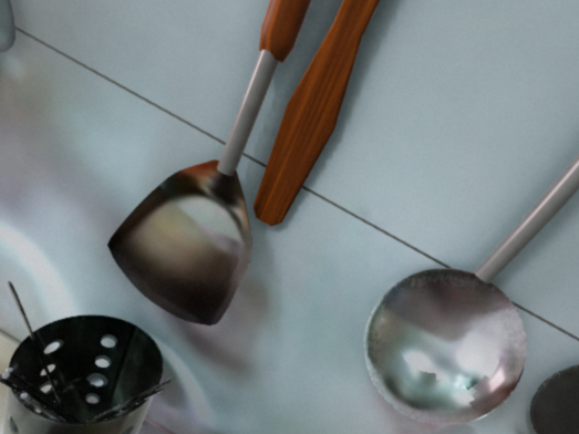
* **the metal spatula at pixel column 198, row 230 depth estimate (centimetres):** 26.6
* **the hanging ladle at pixel column 462, row 360 camera range (centimetres):** 24.2
* **nearer item, the spot at pixel column 410, row 319 vs the spot at pixel column 279, row 42:** spot at pixel column 279, row 42
* **viewer distance to the spot at pixel column 69, row 333 (centimetres):** 30.4
* **range to the spot at pixel column 190, row 267 (centimetres):** 25.9
* **the spot at pixel column 279, row 204 depth (centimetres):** 25.9
